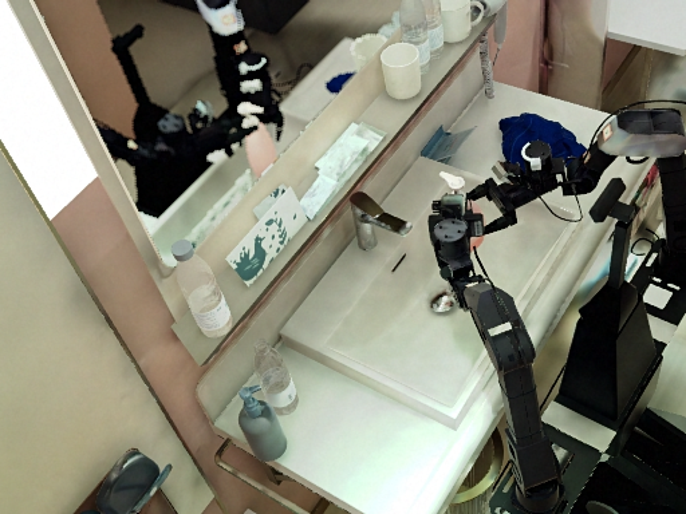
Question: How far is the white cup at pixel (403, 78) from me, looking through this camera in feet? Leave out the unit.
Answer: 6.0

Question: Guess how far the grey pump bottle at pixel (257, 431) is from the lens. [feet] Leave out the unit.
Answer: 5.4

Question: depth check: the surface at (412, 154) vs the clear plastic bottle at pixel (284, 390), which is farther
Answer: surface at (412, 154)

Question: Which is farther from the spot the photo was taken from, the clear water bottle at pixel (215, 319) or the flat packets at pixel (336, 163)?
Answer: flat packets

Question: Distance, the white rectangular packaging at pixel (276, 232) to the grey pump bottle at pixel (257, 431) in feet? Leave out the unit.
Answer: 1.2

